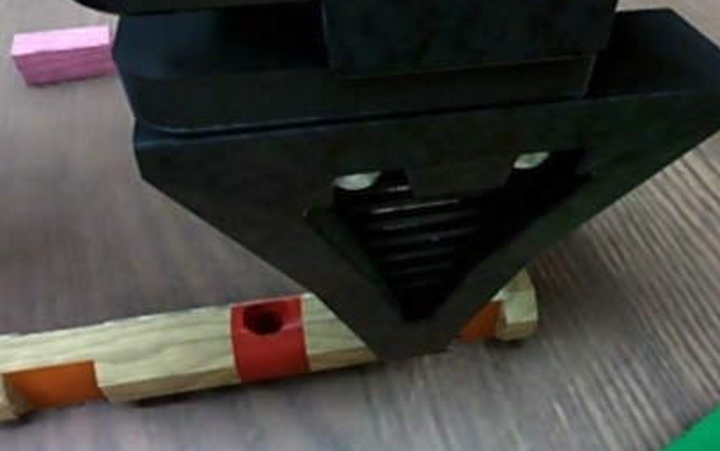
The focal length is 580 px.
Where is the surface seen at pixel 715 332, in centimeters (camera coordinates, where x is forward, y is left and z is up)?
(16.4, -10.8, -3.2)

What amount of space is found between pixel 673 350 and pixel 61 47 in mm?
264

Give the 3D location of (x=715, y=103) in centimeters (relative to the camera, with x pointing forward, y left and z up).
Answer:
(6.4, -4.1, 1.4)

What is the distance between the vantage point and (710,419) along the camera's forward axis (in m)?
0.13

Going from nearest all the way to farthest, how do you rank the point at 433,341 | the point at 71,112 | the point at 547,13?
the point at 547,13
the point at 433,341
the point at 71,112

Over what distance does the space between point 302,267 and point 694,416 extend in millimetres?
125

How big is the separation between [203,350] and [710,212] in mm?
178

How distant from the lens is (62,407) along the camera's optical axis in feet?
0.53

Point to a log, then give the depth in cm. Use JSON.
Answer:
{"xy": [66, 366], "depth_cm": 14.8}

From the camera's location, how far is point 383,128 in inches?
2.32

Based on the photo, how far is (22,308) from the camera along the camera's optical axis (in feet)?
0.61

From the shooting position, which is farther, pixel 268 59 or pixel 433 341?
pixel 433 341

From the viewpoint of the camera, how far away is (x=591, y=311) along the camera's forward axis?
17.2 centimetres

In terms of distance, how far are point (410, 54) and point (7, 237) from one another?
198 millimetres

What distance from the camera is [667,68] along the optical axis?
0.212 ft

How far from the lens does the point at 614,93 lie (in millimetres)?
61

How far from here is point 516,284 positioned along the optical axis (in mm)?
155

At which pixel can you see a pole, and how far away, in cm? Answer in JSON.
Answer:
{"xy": [71, 55], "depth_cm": 26.7}

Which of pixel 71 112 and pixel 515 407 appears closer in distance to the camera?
pixel 515 407
